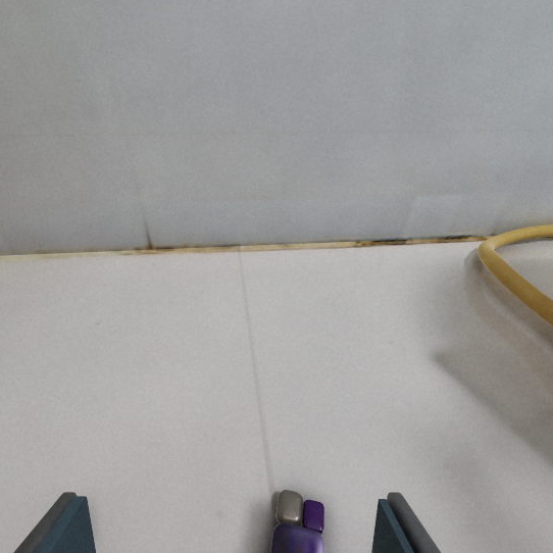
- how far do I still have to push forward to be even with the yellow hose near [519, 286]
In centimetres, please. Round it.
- 19 cm
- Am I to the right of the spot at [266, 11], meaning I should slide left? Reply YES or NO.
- NO
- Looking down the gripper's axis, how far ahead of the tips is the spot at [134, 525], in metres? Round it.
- 0.05 m
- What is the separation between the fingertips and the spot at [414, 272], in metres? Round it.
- 0.32 m
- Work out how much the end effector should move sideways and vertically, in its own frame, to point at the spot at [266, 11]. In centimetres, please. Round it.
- 2 cm to the right, then 26 cm up
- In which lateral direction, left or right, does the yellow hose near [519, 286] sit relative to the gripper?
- right
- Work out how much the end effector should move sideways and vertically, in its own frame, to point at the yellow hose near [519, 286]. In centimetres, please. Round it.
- 25 cm to the right, then 4 cm up
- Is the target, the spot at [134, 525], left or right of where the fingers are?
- left
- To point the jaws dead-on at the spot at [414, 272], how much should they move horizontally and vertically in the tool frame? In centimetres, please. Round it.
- 19 cm to the right, then 4 cm up
